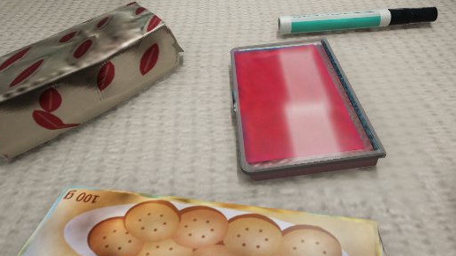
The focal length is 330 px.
The flat case has a width of 80mm.
The camera is separated from the flat case by 226mm.
From where the picture was taken, the teal marker @ (372, 15) is about 302mm away.
